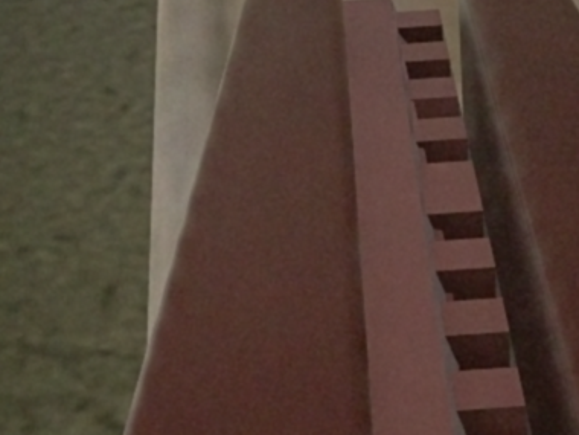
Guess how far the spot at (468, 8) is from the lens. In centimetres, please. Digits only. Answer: 7.2
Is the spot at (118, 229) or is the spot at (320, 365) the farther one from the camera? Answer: spot at (118, 229)
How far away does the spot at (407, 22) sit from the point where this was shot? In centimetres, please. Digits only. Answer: 7.4
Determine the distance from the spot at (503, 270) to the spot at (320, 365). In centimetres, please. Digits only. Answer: 1.8
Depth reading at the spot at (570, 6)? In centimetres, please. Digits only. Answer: 7.1
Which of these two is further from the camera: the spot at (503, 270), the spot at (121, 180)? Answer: spot at (121, 180)
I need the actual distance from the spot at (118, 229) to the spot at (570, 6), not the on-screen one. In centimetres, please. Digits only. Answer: 140.8
